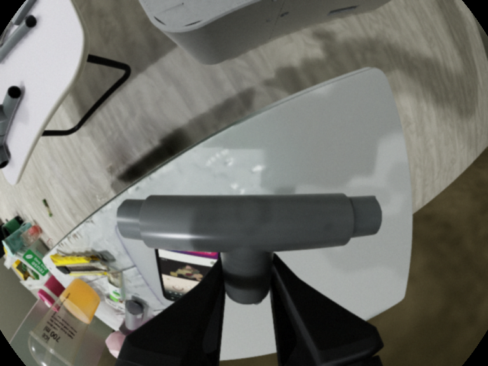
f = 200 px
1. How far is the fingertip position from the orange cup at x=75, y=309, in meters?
Distance is 0.33 meters.
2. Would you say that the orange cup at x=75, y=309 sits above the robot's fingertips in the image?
No.
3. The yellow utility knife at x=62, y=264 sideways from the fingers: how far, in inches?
12 inches left to line up with the yellow utility knife at x=62, y=264.
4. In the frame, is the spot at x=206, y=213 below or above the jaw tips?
The spot at x=206, y=213 appears above the jaw tips in the frame.
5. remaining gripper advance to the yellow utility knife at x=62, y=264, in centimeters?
Something like 5 centimeters.
